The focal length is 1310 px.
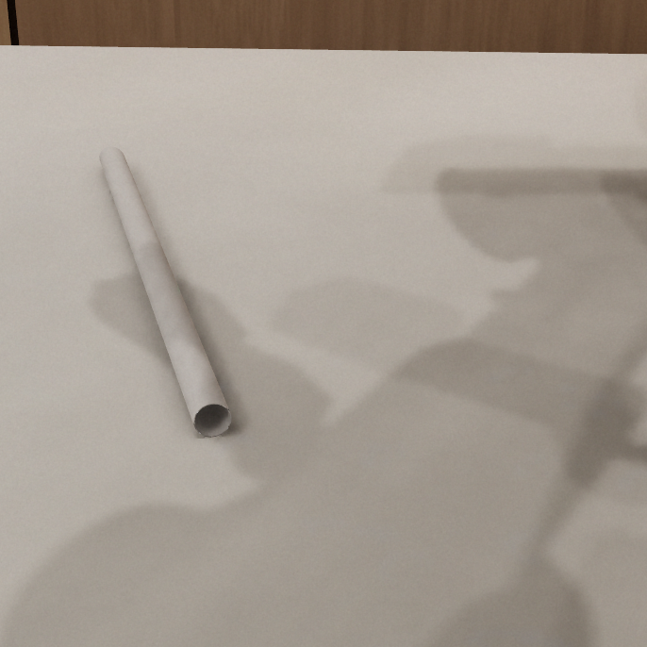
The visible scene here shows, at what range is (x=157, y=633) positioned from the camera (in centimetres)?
25.1

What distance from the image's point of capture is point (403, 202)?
471 mm

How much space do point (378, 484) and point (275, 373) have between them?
60 millimetres

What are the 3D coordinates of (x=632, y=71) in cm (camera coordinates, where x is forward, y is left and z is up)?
(63.1, -14.4, 11.8)

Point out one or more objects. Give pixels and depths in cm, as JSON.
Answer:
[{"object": "white straw", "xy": [166, 308], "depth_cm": 36.6}]

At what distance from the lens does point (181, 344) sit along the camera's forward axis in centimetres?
34.5

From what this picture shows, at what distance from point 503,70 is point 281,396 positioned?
13.35 inches

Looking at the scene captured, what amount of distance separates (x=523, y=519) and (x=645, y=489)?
0.03 m

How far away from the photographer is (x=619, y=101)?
0.59m

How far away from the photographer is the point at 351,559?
0.28 metres

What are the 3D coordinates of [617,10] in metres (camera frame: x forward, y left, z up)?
(0.656, -0.142, 0.151)

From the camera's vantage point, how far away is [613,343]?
36.9 centimetres

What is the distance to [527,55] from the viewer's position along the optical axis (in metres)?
0.66

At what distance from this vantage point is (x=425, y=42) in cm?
67.0
